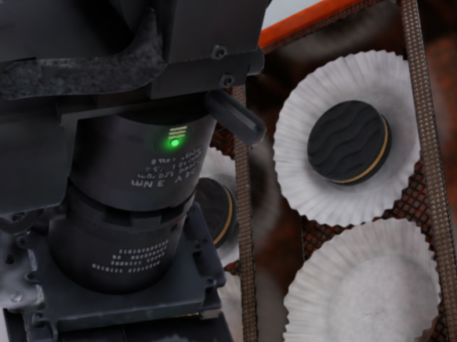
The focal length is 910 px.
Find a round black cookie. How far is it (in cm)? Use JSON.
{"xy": [361, 142], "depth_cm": 48.1}
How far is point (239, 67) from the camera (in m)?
0.30
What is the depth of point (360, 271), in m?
0.47
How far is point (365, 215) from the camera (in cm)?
47.1
